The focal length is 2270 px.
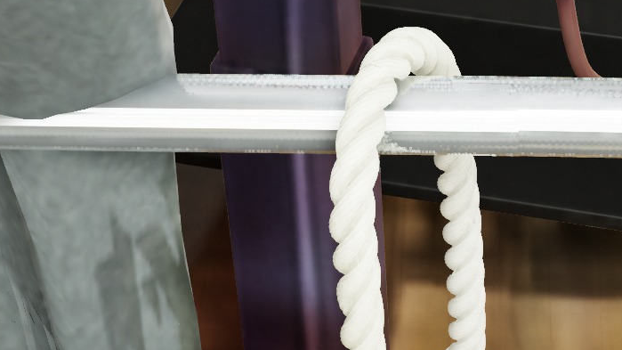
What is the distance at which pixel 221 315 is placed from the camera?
177.0 cm

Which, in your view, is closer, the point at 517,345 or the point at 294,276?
the point at 294,276

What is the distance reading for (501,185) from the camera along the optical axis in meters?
1.661

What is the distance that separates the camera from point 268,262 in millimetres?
1392

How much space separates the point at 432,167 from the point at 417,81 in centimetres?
106.9

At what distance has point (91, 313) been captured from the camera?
682mm

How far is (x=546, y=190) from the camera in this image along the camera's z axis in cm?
165.3

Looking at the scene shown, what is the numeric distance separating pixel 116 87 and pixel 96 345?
108 mm

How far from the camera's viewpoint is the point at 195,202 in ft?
6.128

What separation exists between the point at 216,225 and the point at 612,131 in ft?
4.110

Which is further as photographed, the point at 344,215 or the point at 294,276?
the point at 294,276

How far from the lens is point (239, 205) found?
1367mm

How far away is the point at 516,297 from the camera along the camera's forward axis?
5.778 ft

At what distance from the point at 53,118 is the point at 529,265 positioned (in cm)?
119.1

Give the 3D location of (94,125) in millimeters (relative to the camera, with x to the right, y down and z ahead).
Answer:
(-59, -14, 621)

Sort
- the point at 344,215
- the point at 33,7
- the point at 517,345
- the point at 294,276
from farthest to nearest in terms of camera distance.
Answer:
the point at 517,345
the point at 294,276
the point at 344,215
the point at 33,7

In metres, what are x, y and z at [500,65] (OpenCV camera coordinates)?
(0.141, -0.082, 1.688)
